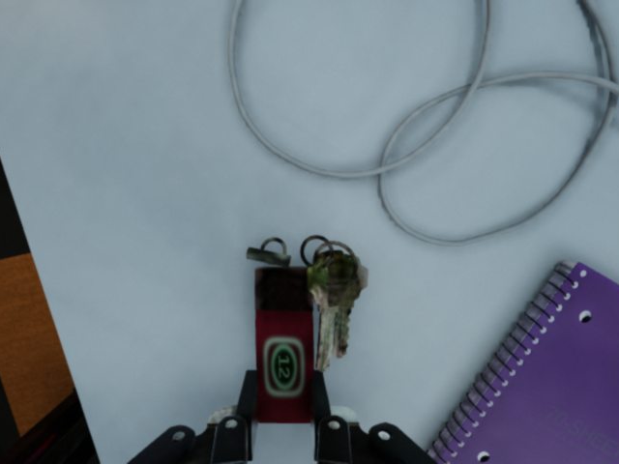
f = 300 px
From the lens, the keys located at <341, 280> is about 15.7cm away.
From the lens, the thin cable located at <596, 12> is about 18.2cm away.
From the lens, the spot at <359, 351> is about 20.2cm away.
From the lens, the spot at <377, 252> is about 19.5cm away.
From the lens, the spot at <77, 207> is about 18.3cm away.
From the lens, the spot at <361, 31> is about 18.1cm away.
